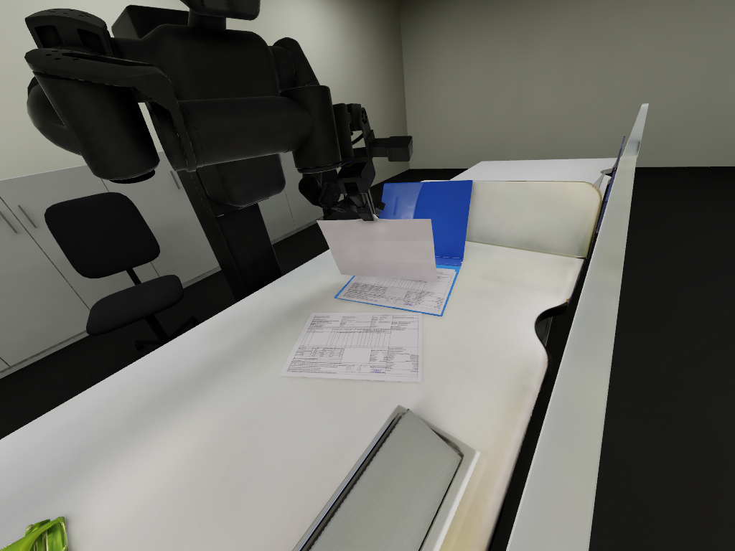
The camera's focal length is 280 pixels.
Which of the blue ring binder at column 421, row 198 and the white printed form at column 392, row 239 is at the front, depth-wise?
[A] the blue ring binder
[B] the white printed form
[B]
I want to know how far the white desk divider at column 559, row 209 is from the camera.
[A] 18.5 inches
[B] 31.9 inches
[B]
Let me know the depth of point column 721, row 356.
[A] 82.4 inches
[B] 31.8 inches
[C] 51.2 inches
[C]
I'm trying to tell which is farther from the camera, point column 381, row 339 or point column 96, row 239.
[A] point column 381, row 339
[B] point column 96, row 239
[B]
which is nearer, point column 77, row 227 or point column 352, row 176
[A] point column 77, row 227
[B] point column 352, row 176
[B]
